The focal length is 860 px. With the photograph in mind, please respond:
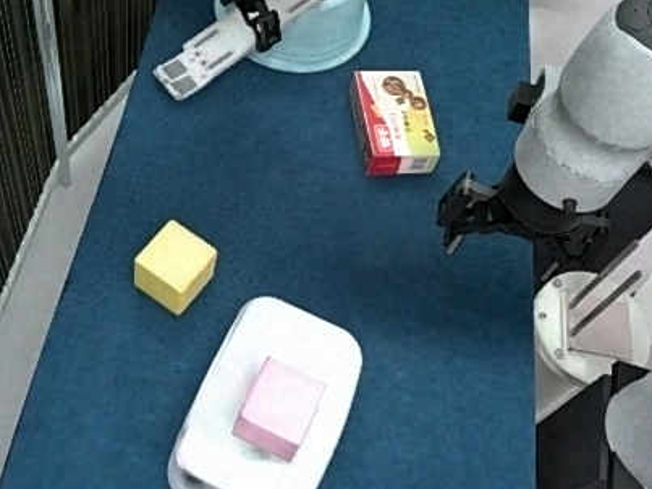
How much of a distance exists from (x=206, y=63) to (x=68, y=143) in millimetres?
757

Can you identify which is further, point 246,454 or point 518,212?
point 246,454

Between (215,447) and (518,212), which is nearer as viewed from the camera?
(518,212)

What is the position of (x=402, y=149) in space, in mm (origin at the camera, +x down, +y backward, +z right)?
(-132, -1197, 106)

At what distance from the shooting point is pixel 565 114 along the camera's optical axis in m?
0.607

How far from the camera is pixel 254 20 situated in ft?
3.682

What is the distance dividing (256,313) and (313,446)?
0.528 ft

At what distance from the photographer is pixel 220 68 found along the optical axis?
120.2 centimetres

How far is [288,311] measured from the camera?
1001mm

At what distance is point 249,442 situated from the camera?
0.919m

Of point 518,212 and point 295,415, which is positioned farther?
point 295,415

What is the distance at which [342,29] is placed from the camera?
1275 mm

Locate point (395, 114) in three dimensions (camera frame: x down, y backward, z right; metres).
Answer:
(-0.186, -1.225, 0.099)

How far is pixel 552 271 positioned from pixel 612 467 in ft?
1.283

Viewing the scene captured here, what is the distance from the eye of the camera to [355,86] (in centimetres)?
125.2

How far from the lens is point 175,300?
103.7 cm

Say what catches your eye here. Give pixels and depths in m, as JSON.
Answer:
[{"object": "white folding stand", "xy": [198, 63], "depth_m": 1.206}, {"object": "yellow cube", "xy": [182, 258], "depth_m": 1.031}, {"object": "pink cube", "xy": [283, 410], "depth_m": 0.873}, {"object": "white box", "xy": [254, 329], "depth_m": 0.983}]

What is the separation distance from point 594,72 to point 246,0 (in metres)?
0.626
